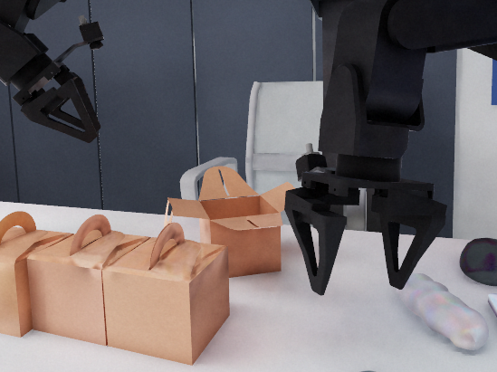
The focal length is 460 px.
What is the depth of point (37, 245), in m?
0.530
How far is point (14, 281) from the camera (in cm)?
48.2
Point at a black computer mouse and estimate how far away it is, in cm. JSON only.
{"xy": [483, 260], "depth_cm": 58.4}
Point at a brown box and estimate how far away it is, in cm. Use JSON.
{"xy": [174, 315], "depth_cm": 43.4}
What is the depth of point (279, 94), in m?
1.956
